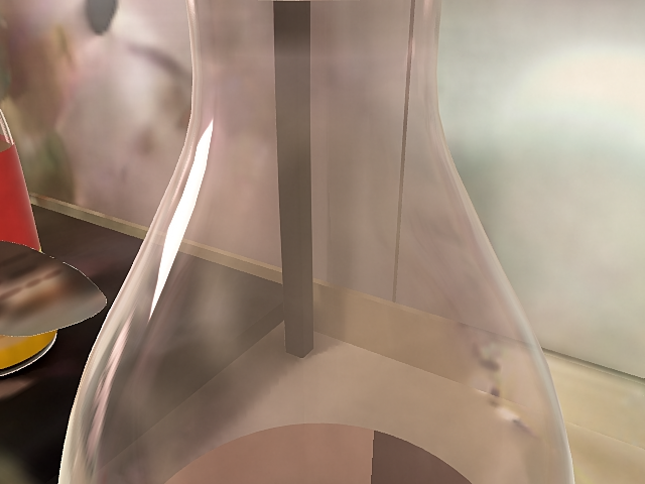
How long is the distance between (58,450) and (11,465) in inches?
0.61

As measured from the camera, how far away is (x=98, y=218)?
410 mm

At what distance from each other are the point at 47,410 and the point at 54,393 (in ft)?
0.03

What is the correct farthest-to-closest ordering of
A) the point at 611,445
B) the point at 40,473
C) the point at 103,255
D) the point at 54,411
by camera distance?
the point at 103,255 → the point at 611,445 → the point at 54,411 → the point at 40,473

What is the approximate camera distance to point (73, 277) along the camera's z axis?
164 mm

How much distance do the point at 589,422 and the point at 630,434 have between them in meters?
0.02

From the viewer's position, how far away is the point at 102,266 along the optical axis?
338 mm

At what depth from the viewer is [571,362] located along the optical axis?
0.833ft

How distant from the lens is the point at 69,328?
0.915 ft

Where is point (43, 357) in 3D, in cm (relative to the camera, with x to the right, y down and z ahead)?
(-12.8, 5.3, 25.7)

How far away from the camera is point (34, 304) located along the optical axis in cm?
15.5

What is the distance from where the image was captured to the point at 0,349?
0.778ft

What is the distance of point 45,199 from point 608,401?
0.41 m

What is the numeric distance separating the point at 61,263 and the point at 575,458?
222 mm

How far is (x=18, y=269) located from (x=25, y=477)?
3.57 inches

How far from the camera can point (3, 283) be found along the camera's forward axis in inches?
5.78

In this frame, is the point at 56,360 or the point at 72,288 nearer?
the point at 72,288

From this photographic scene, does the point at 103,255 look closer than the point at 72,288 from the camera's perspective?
No

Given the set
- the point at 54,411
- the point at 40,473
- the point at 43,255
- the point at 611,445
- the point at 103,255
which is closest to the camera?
the point at 43,255

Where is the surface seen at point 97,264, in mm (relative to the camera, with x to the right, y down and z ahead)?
(-136, 14, 340)

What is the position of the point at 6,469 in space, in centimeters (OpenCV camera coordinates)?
(-11.2, 8.0, 19.9)

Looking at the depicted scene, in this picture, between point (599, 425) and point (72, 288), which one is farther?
point (599, 425)

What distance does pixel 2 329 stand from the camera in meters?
0.15
